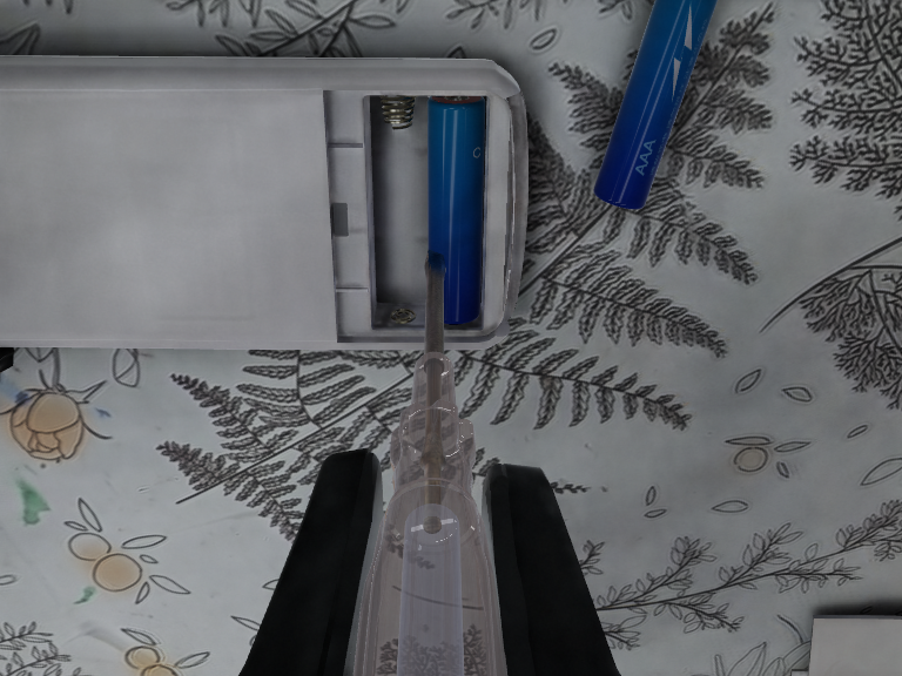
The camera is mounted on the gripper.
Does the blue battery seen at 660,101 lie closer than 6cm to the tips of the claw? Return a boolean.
False
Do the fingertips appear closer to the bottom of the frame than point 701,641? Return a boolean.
False
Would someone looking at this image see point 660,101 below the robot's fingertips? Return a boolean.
False
